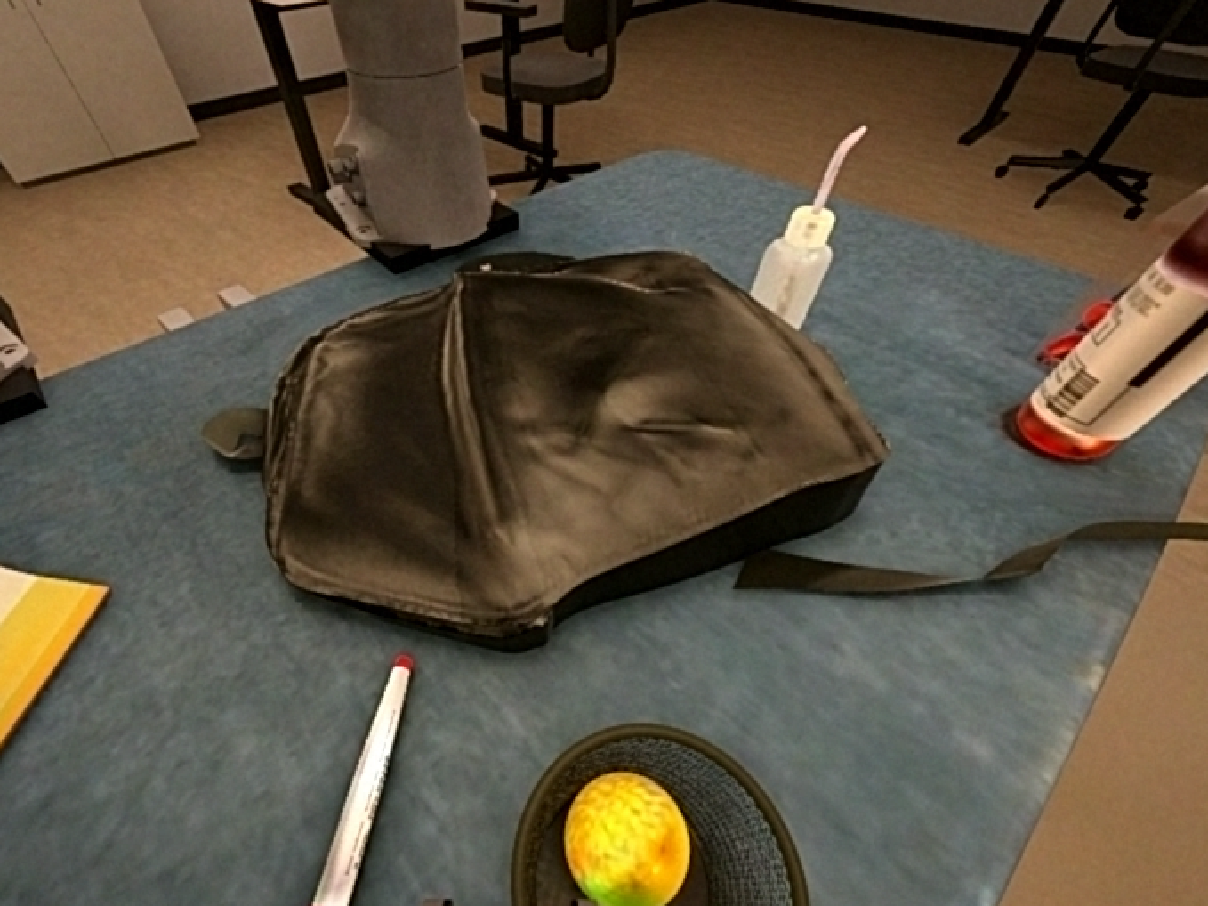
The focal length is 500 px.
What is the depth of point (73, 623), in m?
0.299
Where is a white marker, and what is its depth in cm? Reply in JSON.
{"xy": [365, 785], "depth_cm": 23.9}
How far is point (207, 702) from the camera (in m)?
0.276
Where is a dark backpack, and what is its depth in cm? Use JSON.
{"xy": [634, 467], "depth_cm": 29.7}
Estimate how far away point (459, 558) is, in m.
0.290
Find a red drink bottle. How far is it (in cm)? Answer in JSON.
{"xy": [1157, 337], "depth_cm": 31.1}
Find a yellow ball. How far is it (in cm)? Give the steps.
Pixel: (636, 855)
Edge pixels: (565, 844), (688, 844)
Size in pixels = 688 - 565 = 123 px
Actual size ~ 4.9 cm
Depth = focal length * actual size / size in pixels = 500 * 4.9 / 123 = 19.9 cm
